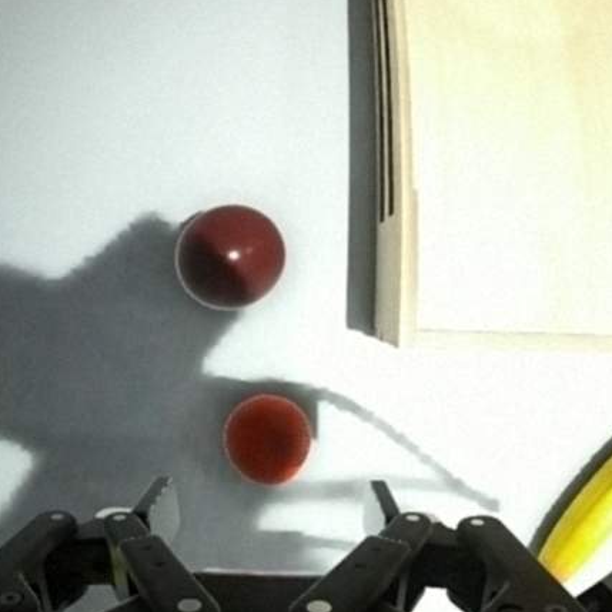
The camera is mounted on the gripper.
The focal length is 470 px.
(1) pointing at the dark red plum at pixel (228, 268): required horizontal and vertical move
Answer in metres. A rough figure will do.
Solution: 0.02 m to the left and 0.09 m up, roughly.
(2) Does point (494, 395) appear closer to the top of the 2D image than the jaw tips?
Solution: Yes.
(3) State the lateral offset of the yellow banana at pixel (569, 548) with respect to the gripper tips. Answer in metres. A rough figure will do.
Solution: Around 0.19 m to the right.
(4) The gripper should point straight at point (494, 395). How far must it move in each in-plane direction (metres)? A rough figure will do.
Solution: Just 0.13 m to the right and 0.02 m up.
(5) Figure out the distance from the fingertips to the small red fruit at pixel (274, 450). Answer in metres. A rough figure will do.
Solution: It measures 0.04 m.
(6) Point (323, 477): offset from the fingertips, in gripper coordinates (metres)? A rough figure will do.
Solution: In the end effector's own frame, reaching point (323, 477) takes a move of 0.03 m to the right, 0.02 m down and 0.08 m forward.
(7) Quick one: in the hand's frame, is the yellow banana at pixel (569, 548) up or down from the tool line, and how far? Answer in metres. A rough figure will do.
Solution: For the arm to point straight at the yellow banana at pixel (569, 548), its up/down shift in the gripper frame is 0.07 m down.
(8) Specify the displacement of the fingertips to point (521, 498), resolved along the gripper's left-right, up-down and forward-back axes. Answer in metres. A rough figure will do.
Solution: Travel 0.16 m to the right, 0.05 m down and 0.08 m forward.
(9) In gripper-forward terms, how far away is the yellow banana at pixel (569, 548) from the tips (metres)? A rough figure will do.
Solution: The yellow banana at pixel (569, 548) is 0.05 m ahead.
